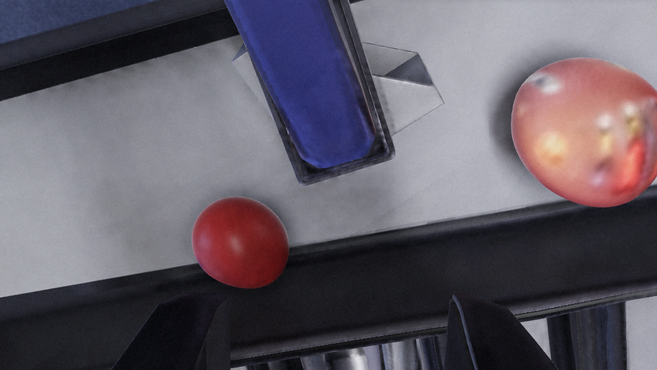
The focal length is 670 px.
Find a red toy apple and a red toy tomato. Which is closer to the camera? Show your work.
Red toy apple: pixel (243, 236), depth ≈ 20.7 cm
Red toy tomato: pixel (598, 157), depth ≈ 18.1 cm
Compare the depths: 18.1 < 20.7
Closer to the camera: red toy tomato
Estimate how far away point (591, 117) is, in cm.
18.0
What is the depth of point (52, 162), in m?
0.230
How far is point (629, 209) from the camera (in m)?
0.229
